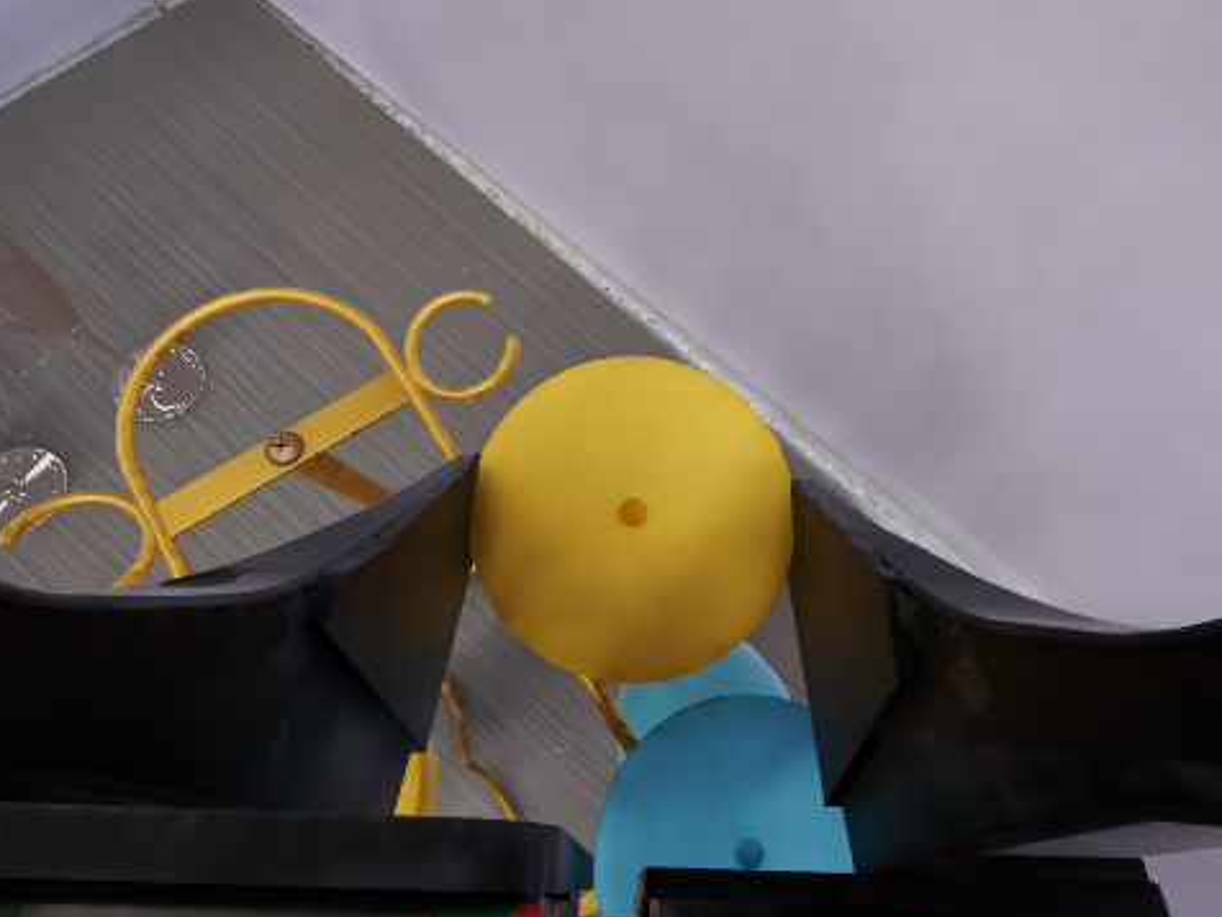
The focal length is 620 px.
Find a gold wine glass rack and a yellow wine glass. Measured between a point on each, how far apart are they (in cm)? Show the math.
Gold wine glass rack: at (376, 404), depth ≈ 18.1 cm
Yellow wine glass: at (625, 540), depth ≈ 14.5 cm
Offset across the image ≈ 8.2 cm
Depth offset = 18.1 - 14.5 = 3.6 cm
Distance = sqrt(offset across the image^2 + depth offset^2) = sqrt(8.2^2 + 3.6^2) = 9.0 cm
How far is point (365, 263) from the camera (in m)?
0.56
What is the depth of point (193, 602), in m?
0.06
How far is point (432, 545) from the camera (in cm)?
11.6
